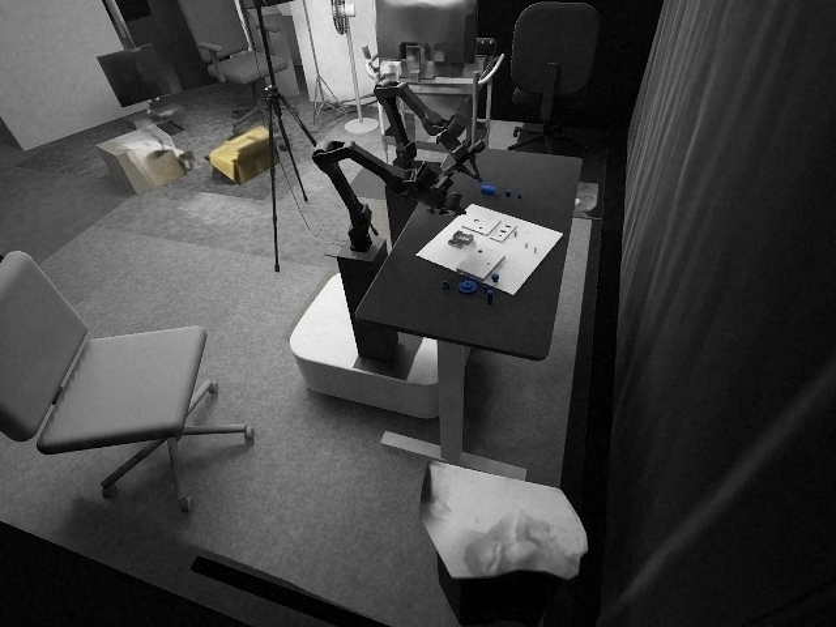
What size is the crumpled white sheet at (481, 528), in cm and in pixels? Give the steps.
Actual span ≈ 44.1 cm
Opposite edges: (419, 514), (587, 552)
Span in the image = sqrt((587 - 419)^2 + (552 - 514)^2) = 172 px
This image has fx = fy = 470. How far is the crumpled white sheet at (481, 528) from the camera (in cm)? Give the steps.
Distance = focal length * actual span / span in the image = 470 * 44.1 / 172 = 120.5 cm
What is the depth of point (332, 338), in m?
2.172
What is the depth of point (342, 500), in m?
1.934
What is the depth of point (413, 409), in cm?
210.7
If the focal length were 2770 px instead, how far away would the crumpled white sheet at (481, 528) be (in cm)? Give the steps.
Distance = focal length * actual span / span in the image = 2770 * 44.1 / 172 = 710.2 cm
